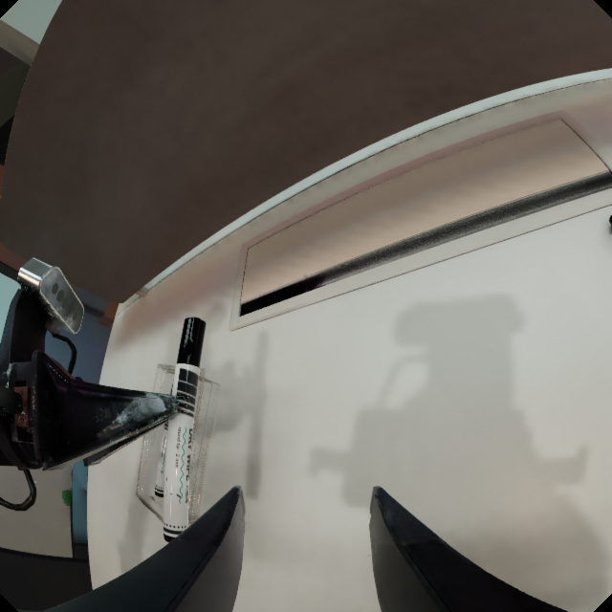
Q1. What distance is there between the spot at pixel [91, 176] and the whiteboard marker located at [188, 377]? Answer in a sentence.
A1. From the spot at pixel [91, 176] to the whiteboard marker located at [188, 377] it is 29.2 centimetres.

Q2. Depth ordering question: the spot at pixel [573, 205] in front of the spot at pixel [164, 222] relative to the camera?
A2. Yes

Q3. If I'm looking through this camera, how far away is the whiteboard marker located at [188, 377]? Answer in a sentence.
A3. The distance between the lens and the whiteboard marker located at [188, 377] is 15.9 centimetres.

